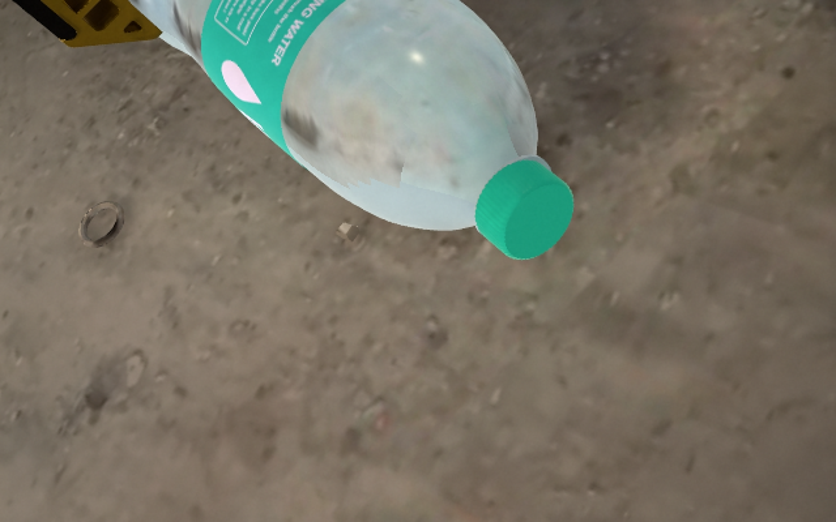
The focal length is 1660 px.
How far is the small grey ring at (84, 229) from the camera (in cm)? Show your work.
Physical span ≈ 2.3 cm
Opposite edges: (82, 243), (121, 205)
Span in pixels = √((121 − 82)² + (243 − 205)²) = 54 px
Depth = focal length × physical span / span in pixels = 1660 × 2.3 / 54 = 70.7 cm
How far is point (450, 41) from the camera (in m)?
0.565
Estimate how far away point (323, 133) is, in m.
0.577
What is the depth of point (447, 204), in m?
0.557
